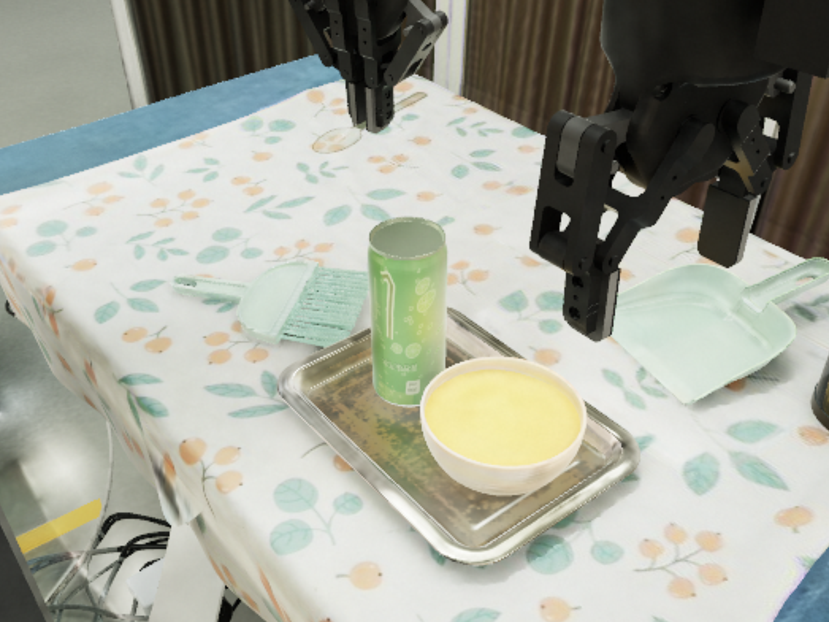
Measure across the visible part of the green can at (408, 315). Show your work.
Actual size: about 14.8 cm
Edges: (408, 216), (408, 406)
Size in pixels = 406 - 216 = 190 px
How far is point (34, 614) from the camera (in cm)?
92.9
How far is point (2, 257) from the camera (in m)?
0.92
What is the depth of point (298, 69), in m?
1.26
